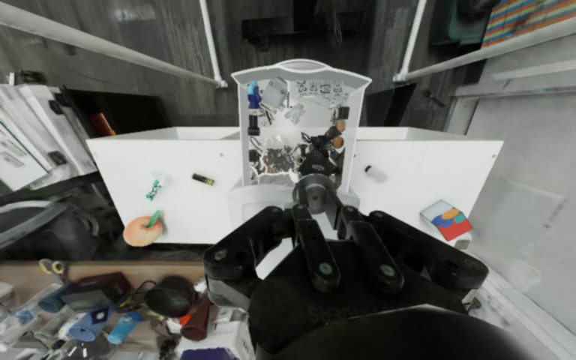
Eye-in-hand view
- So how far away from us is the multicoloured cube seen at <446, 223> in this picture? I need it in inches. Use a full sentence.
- Seen from the camera, the multicoloured cube seen at <446, 223> lies at a depth of 14.6 inches.
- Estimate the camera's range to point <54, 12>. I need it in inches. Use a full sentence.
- The z-distance from the camera to point <54, 12> is 38.2 inches.
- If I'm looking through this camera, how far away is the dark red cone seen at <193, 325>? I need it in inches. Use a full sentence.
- The distance from the camera to the dark red cone seen at <193, 325> comes out to 21.8 inches.
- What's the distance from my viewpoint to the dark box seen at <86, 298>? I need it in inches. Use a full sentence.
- The depth of the dark box seen at <86, 298> is 24.1 inches.
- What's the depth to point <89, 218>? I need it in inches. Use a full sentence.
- The range from the camera to point <89, 218> is 36.2 inches.
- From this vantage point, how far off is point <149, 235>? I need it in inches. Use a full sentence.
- The distance from the camera to point <149, 235> is 16.3 inches.
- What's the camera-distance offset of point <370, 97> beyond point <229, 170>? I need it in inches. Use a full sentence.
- Subtracting the depth of point <229, 170> from that of point <370, 97> gives 24.1 inches.
